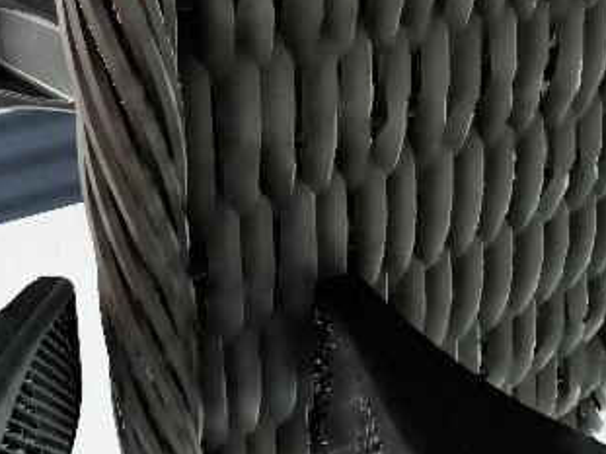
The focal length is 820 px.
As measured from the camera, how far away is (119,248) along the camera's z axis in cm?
9.8

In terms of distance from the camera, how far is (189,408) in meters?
0.12

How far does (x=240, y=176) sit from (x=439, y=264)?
43 mm

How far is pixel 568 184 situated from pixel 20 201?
4.943ft

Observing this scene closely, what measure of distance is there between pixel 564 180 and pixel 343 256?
0.04 metres

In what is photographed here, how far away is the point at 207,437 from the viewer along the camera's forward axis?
0.13 metres

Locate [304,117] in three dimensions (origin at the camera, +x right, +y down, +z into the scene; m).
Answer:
(0.000, -0.014, 0.109)

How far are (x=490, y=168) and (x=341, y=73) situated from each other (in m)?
0.03

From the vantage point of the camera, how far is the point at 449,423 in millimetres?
79

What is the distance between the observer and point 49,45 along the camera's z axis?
22.3 centimetres

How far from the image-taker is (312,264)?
0.391ft

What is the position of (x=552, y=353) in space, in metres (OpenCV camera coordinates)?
(0.046, 0.024, 0.159)

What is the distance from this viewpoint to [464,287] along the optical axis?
13.9 centimetres

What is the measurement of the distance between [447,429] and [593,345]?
0.10 meters

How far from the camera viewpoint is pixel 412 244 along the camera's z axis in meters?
0.13

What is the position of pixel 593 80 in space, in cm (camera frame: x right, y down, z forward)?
(4.3, -2.2, 13.0)

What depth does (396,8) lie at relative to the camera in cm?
10.6
